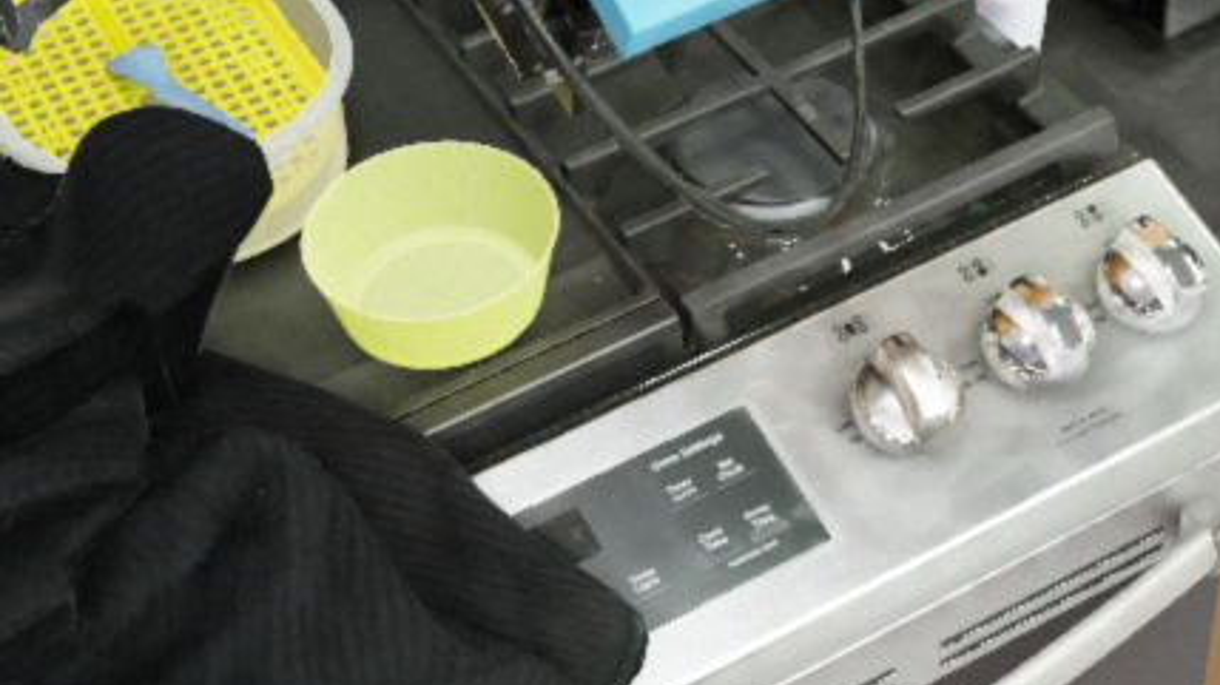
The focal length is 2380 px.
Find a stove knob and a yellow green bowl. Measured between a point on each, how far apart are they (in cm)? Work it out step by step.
Stove knob: at (1144, 262), depth: about 112.6 cm
Yellow green bowl: at (487, 220), depth: about 114.8 cm
Offset across the image: about 31.4 cm
Depth offset = 114.8 - 112.6 = 2.2 cm
Distance = sqrt(offset across the image^2 + depth offset^2) = sqrt(31.4^2 + 2.2^2) = 31.5 cm
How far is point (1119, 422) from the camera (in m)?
1.110
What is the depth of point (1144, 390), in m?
1.120
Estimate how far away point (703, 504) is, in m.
1.068
